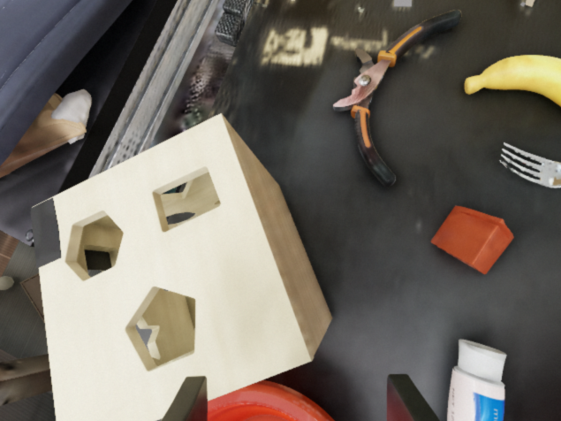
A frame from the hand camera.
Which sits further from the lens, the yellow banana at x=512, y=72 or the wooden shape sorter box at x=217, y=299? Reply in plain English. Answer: That would be the yellow banana.
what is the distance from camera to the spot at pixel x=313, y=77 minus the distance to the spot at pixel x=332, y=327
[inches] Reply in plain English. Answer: It's 2.5 in deeper.
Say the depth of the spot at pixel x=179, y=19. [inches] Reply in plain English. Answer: The camera is 12.6 in from the spot at pixel x=179, y=19.
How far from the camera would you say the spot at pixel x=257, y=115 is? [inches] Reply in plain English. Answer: The depth is 12.9 in.
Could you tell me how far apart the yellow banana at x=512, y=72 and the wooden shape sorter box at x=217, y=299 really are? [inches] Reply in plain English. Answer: I get 12.0 in.
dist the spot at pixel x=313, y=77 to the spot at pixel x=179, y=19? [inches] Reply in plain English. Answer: Around 6.3 in.
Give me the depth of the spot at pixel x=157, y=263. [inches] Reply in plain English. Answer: Close to 6.2 in.
